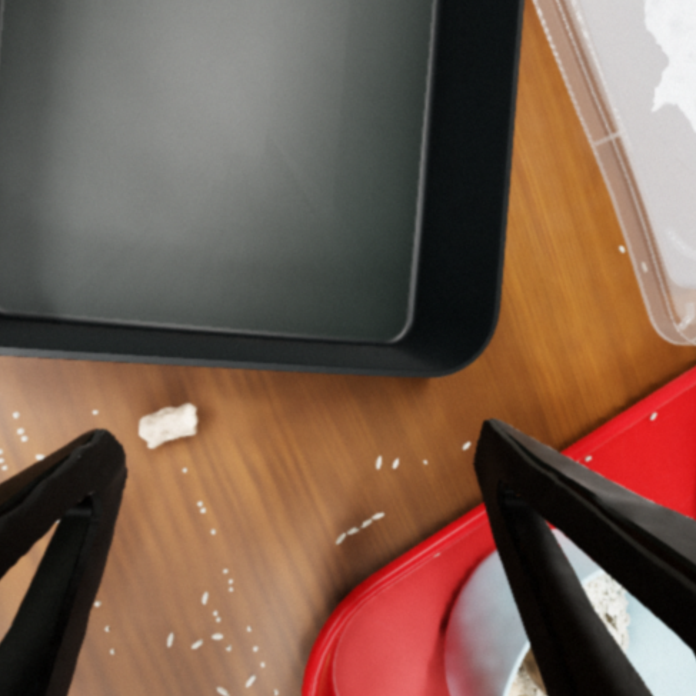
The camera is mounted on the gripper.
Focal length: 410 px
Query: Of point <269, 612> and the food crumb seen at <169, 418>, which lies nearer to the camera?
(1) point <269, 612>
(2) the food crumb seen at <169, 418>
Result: 2
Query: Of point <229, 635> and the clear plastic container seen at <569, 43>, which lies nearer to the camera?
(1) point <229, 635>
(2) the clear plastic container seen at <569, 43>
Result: 1
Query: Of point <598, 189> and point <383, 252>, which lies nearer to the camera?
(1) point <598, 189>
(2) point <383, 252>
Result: 2
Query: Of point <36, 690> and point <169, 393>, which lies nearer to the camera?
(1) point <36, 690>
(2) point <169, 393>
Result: 1
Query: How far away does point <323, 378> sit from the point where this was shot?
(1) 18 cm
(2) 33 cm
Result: 1
